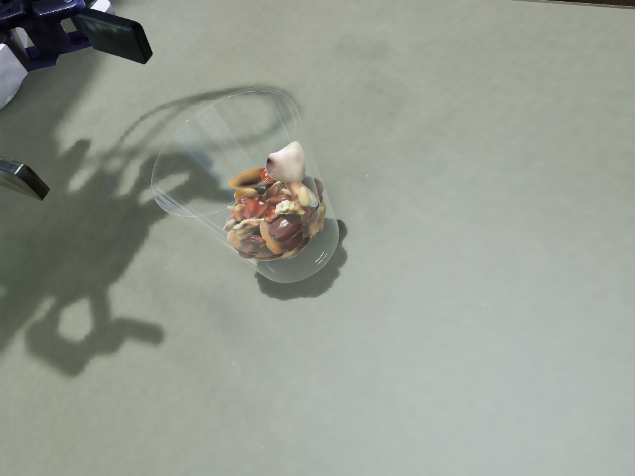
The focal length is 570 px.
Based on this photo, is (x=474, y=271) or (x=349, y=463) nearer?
(x=349, y=463)

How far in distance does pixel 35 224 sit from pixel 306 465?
307 millimetres

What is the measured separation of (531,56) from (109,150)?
318 millimetres

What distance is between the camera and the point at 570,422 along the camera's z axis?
0.211m

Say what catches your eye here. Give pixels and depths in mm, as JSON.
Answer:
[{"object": "small clear cup", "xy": [232, 134], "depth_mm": 292}]

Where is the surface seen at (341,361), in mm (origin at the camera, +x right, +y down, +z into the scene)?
(11, 57, 264)

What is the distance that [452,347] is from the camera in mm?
246

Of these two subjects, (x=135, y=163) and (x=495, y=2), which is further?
(x=135, y=163)

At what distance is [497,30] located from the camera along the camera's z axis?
34.9 centimetres

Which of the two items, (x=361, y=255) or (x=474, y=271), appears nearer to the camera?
(x=474, y=271)

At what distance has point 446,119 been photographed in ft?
1.062

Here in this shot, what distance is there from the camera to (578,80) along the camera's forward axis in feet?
0.987

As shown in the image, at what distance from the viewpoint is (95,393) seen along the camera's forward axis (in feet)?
1.034

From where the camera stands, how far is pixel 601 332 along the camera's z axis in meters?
0.225

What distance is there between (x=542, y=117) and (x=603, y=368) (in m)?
0.138

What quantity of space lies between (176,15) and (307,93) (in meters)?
0.231

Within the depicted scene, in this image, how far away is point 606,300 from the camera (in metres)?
0.231

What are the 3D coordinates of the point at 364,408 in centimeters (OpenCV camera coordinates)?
(2.1, 7.4, 24.7)
